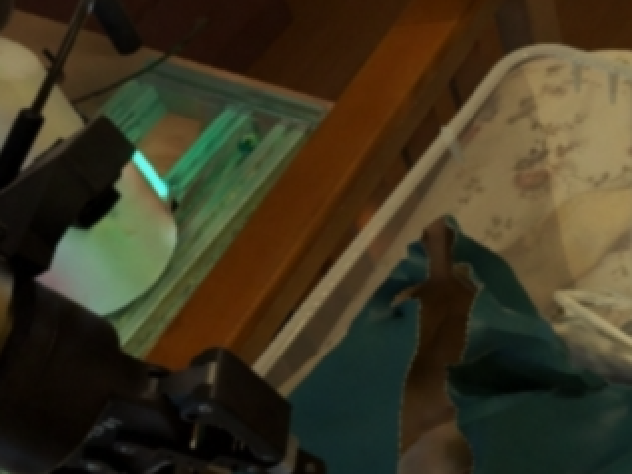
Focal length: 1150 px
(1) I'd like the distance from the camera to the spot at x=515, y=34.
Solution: about 1275 mm
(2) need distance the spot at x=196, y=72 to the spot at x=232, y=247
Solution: about 315 mm
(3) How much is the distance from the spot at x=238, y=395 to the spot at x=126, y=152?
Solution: about 117 mm
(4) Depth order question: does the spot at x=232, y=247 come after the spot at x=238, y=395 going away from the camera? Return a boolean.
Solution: true
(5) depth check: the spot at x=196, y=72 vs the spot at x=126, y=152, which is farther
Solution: the spot at x=196, y=72
